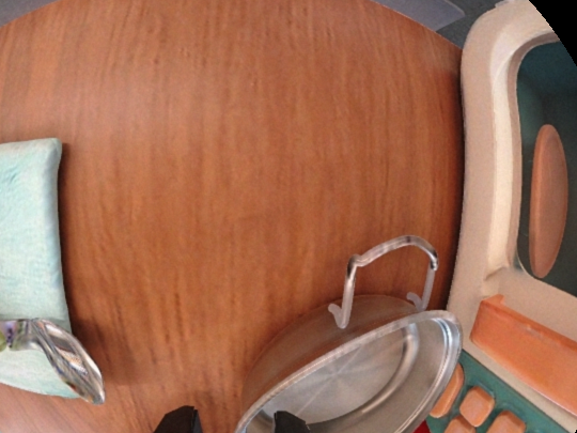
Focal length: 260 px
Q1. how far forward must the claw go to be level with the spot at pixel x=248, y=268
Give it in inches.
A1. 0.7 inches

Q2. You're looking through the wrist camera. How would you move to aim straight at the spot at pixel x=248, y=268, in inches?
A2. right: 0.2 inches, up: 2.3 inches

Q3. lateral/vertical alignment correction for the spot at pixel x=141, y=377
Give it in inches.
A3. left: 1.5 inches, up: 0.5 inches

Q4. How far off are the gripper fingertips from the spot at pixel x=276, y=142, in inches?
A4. 4.0 inches

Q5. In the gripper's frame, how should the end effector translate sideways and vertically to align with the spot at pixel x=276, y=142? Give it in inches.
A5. right: 0.6 inches, up: 3.9 inches

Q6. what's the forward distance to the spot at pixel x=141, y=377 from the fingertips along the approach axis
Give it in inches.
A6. 0.4 inches

